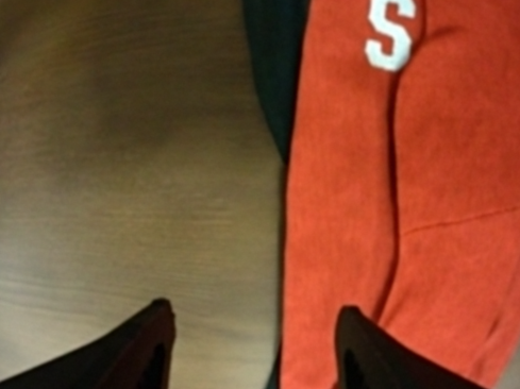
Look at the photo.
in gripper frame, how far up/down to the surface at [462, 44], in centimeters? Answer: 10.4 centimeters up
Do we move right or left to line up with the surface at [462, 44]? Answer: right
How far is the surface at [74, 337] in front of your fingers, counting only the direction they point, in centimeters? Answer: 4.9 centimeters
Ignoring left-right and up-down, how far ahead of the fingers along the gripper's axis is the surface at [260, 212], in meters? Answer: 0.073 meters
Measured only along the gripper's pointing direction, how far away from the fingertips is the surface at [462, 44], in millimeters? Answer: 81 millimeters
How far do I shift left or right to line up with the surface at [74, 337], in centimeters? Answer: 13.0 centimeters left
